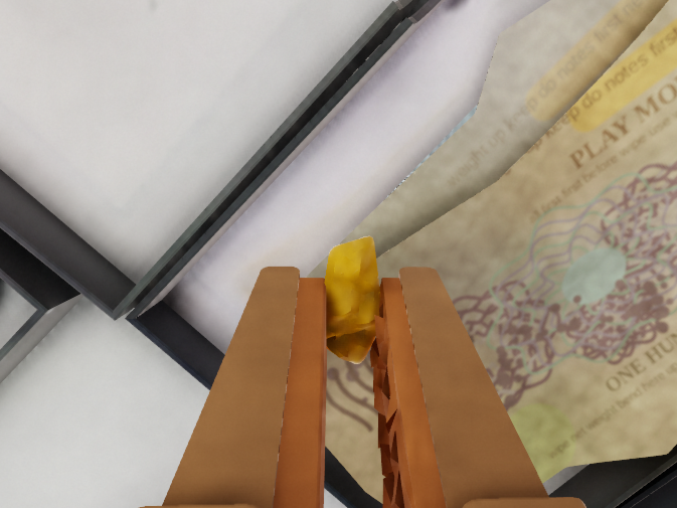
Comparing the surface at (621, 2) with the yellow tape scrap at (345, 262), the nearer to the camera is the yellow tape scrap at (345, 262).
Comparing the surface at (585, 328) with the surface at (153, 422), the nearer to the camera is the surface at (585, 328).
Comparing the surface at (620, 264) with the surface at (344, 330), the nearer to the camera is the surface at (344, 330).
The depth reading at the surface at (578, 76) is 10.6 centimeters.
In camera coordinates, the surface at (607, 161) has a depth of 10.5 centimeters.
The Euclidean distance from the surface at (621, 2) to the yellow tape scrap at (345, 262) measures 8.2 centimeters.
